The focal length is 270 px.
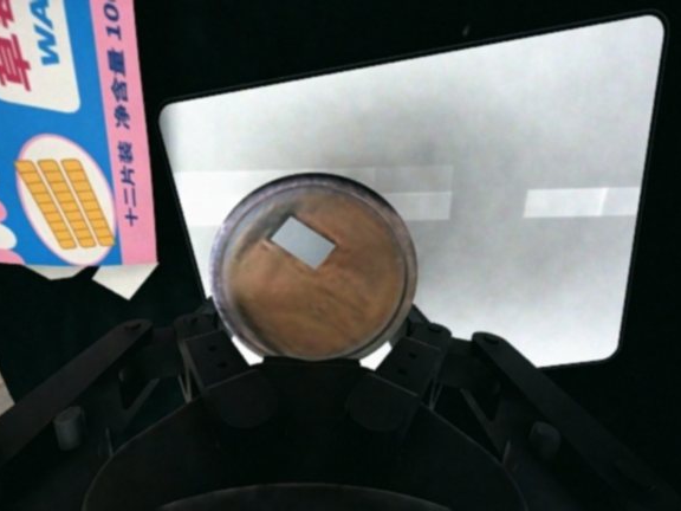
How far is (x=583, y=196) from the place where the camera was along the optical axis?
0.191 metres

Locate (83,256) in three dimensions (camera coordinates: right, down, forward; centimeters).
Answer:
(-15.7, 0.0, 14.4)

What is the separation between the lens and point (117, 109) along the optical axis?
12.5cm

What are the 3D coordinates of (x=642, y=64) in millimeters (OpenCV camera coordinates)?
(171, -110, 173)

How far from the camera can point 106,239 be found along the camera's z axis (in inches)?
5.67

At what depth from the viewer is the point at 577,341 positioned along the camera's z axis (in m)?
0.221

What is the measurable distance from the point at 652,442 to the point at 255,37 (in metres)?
0.445

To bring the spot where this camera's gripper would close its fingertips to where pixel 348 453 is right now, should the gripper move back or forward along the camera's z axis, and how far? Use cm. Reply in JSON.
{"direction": "back", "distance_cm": 9.7}

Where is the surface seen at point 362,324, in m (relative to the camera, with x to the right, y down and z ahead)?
(0.007, 0.030, 0.116)

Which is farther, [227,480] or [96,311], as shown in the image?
[96,311]

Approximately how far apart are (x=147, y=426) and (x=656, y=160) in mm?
428

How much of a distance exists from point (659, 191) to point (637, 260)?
4.8 centimetres

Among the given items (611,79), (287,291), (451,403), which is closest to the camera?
(287,291)

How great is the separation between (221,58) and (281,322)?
15.9 centimetres

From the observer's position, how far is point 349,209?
0.103m

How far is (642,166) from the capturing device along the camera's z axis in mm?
189

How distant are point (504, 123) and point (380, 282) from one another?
0.451 ft

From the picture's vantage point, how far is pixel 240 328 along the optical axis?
110 mm

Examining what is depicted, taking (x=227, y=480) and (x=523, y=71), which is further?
(x=523, y=71)

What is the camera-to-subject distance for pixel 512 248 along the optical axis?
0.196 metres

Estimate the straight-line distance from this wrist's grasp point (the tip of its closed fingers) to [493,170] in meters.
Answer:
0.141

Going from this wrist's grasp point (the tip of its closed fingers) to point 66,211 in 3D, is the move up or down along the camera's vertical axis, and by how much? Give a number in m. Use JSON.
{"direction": "up", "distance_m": 0.051}

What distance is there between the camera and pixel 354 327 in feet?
0.381

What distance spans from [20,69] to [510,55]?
250 millimetres

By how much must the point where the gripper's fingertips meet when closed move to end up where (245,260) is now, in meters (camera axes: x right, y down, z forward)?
(-0.021, -0.024, -0.047)

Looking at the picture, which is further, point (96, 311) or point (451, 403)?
point (451, 403)

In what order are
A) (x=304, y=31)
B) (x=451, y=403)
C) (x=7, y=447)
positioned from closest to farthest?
(x=7, y=447), (x=304, y=31), (x=451, y=403)
